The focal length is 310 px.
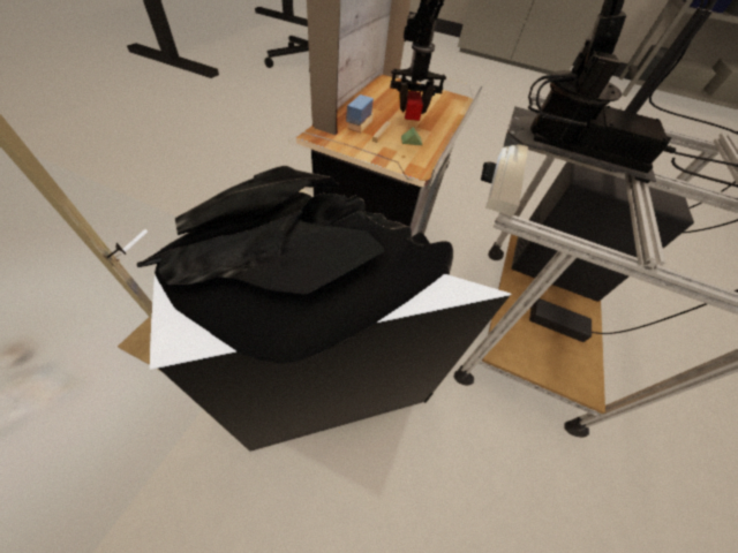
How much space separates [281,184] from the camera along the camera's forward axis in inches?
17.15

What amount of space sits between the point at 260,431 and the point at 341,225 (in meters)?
0.461

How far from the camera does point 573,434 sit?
0.812 meters

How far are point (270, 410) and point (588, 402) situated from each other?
681 millimetres

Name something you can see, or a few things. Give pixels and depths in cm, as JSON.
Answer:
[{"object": "blue block", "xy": [362, 112], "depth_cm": 57.8}, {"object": "black jacket", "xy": [276, 262], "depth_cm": 37.4}, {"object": "black box", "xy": [399, 348], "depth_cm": 48.7}]

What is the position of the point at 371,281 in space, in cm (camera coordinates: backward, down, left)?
(-39.4, 0.7, -0.4)

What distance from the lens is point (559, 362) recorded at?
757 mm

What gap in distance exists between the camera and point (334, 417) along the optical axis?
0.703 m

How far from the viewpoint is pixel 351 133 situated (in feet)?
1.985

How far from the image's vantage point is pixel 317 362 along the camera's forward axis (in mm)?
442

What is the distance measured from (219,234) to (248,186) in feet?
0.271

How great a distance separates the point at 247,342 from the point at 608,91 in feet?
2.124

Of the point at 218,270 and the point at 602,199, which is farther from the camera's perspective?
the point at 602,199

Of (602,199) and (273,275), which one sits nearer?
(273,275)

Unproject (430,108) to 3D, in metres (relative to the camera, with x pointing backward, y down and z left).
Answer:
(-0.705, -0.376, -0.138)

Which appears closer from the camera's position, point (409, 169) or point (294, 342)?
point (294, 342)

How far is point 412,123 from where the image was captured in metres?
0.653

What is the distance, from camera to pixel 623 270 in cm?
44.4
